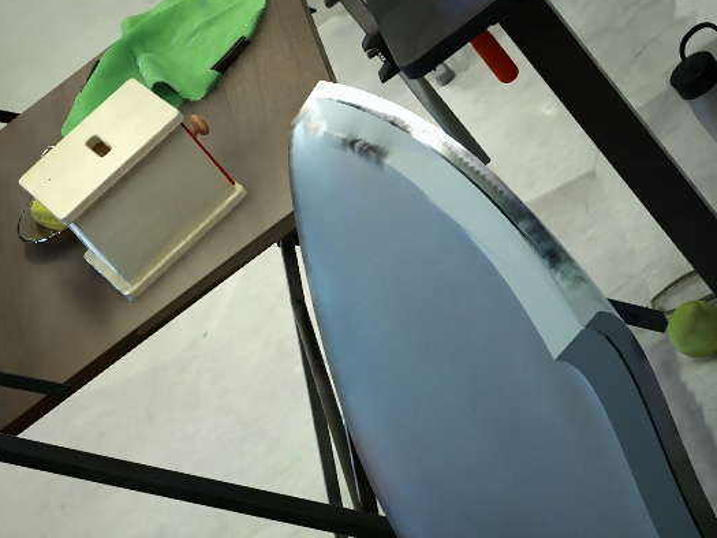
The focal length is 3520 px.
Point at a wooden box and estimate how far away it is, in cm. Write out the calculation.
Position in the image: (150, 190)
Opposite edges: (79, 237), (189, 136)
Apparent size = √((189 − 79)² + (237 − 136)²) = 149 px
True size ≈ 14.2 cm
Distance = focal length × true size ÷ apparent size = 3520 × 14.2 ÷ 149 = 335.5 cm
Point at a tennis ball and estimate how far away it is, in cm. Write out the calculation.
Position in the image: (702, 332)
Opposite edges: (692, 300), (692, 357)
Apparent size = 357 − 300 = 57 px
True size ≈ 6.4 cm
Distance = focal length × true size ÷ apparent size = 3520 × 6.4 ÷ 57 = 395.2 cm
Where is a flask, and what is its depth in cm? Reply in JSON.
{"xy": [697, 67], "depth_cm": 392.4}
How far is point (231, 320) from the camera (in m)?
4.809
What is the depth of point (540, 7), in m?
3.467
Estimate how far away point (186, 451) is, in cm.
460.8
